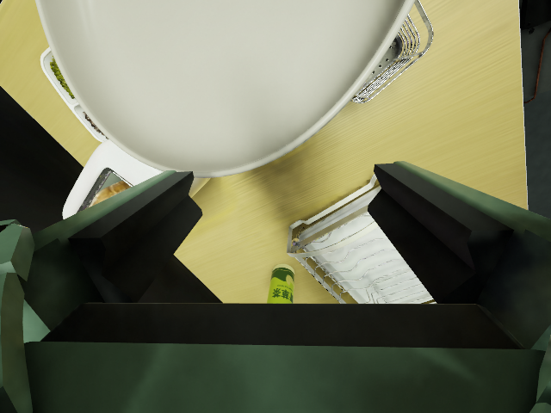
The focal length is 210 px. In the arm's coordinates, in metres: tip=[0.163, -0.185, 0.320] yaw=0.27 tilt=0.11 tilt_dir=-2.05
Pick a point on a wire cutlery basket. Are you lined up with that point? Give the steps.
Wire cutlery basket: pixel (388, 58)
Spot straight below the gripper: (297, 109)
Offset right in the picture ≈ 0.135 m
Offset up in the picture ≈ 0.064 m
Picture right, in the arm's axes = (cos(yaw), sin(yaw)) = (cos(0.27), sin(0.27)) = (0.964, 0.267)
Picture up, in the arm's axes = (-sin(yaw), cos(yaw)) = (-0.267, 0.964)
Move = offset right * picture right + offset up * picture up = 0.135 * (0.964, 0.267) + 0.064 * (-0.267, 0.964) = (0.113, 0.098) m
New position = tip + move = (0.163, -0.185) + (0.113, 0.098) = (0.276, -0.087) m
Distance to move = sqrt(0.113^2 + 0.098^2) = 0.150 m
Lined up (within 0.02 m)? 0.150 >= 0.02, so no
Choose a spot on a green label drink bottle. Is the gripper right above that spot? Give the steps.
Green label drink bottle: pixel (277, 292)
Spot straight below the gripper: (297, 109)
Offset right in the picture ≈ -0.047 m
Offset up in the picture ≈ -0.378 m
Picture right, in the arm's axes = (cos(yaw), sin(yaw)) = (cos(0.27), sin(0.27)) = (0.964, 0.267)
Picture up, in the arm's axes = (-sin(yaw), cos(yaw)) = (-0.267, 0.964)
Move = offset right * picture right + offset up * picture up = -0.047 * (0.964, 0.267) + (-0.378) * (-0.267, 0.964) = (0.056, -0.377) m
New position = tip + move = (0.163, -0.185) + (0.056, -0.377) = (0.219, -0.562) m
Distance to move = sqrt(0.056^2 + (-0.377)^2) = 0.381 m
Lined up (within 0.02 m)? 0.381 >= 0.02, so no
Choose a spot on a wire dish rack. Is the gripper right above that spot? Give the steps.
Wire dish rack: pixel (374, 225)
Spot straight below the gripper: (297, 109)
Offset right in the picture ≈ 0.120 m
Offset up in the picture ≈ -0.157 m
Picture right, in the arm's axes = (cos(yaw), sin(yaw)) = (cos(0.27), sin(0.27)) = (0.964, 0.267)
Picture up, in the arm's axes = (-sin(yaw), cos(yaw)) = (-0.267, 0.964)
Move = offset right * picture right + offset up * picture up = 0.120 * (0.964, 0.267) + (-0.157) * (-0.267, 0.964) = (0.158, -0.119) m
New position = tip + move = (0.163, -0.185) + (0.158, -0.119) = (0.321, -0.304) m
Distance to move = sqrt(0.158^2 + (-0.119)^2) = 0.198 m
Lined up (within 0.02 m)? 0.198 >= 0.02, so no
